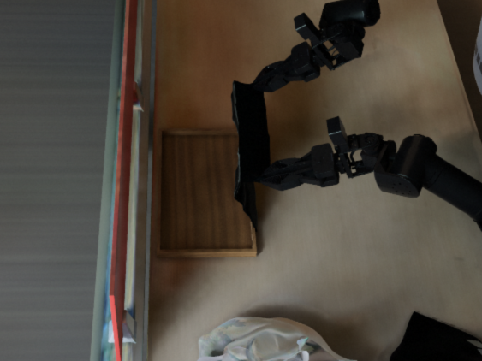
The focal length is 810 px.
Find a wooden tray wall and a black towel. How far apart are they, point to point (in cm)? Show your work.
Wooden tray wall: at (208, 254), depth: about 195.6 cm
Black towel: at (246, 98), depth: about 200.1 cm
Difference across the image: about 38.9 cm
Depth difference = 200.1 - 195.6 = 4.5 cm
Straight-line distance = sqrt(difference across the image^2 + depth difference^2) = sqrt(38.9^2 + 4.5^2) = 39.2 cm
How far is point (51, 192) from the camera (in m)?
2.959
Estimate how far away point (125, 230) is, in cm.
181.4
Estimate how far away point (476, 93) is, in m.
3.434
